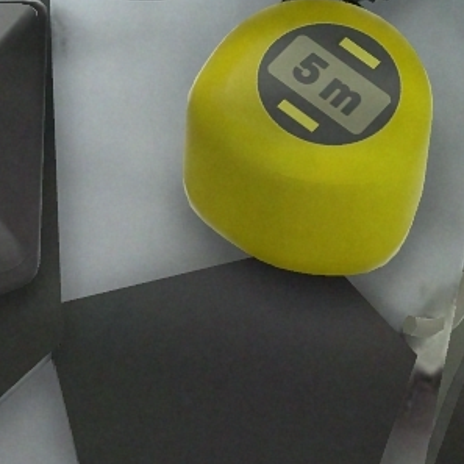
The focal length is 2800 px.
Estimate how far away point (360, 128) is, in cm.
77.5
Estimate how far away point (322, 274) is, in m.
0.790
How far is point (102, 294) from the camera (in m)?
0.793
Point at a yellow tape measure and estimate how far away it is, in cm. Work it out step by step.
Position in the image: (344, 157)
Endpoints: (250, 254), (376, 14)
Size in the image = sqrt((376 - 250)^2 + (254 - 14)^2) = 271 px
Real size: about 7.7 cm
Depth = focal length * real size / size in the image = 2800 * 7.7 / 271 = 79.6 cm
